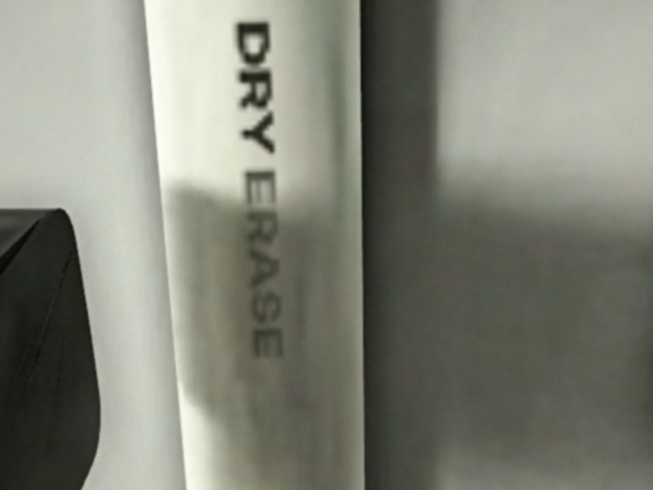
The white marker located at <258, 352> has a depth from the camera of 4 in.
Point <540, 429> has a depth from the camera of 4 in.
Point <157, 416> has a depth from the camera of 5 in.
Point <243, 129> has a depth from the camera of 3 in.
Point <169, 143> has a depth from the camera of 3 in.
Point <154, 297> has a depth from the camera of 4 in.
